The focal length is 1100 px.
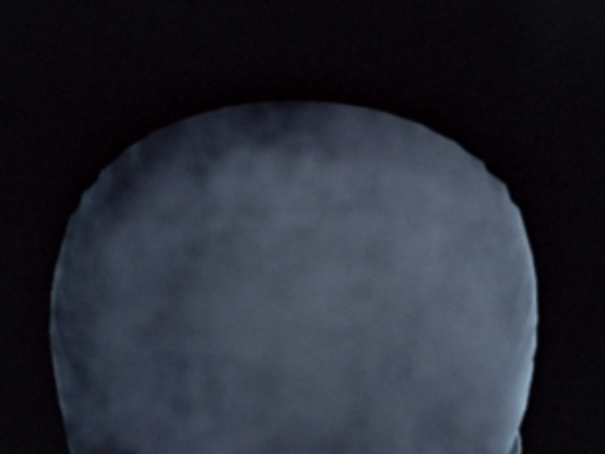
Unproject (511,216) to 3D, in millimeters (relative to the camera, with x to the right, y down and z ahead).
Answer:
(24, -1, 129)

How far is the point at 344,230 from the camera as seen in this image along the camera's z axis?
117mm

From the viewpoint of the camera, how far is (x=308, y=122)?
0.122 meters

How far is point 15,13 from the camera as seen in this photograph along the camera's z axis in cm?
12.1

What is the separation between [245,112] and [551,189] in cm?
4.2

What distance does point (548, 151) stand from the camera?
0.445ft

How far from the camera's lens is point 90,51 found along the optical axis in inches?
4.90

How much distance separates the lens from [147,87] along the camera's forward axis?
12.8cm

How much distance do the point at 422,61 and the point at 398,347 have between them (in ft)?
0.107

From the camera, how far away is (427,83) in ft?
0.420

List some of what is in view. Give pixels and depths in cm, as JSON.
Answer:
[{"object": "computer mouse", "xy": [307, 402], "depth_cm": 12.0}]

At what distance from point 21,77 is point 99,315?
0.095 ft

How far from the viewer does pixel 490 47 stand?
0.408ft

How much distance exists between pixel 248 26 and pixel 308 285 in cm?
2.9

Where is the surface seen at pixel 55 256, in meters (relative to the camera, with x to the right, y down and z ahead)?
(-0.033, 0.004, 0.149)
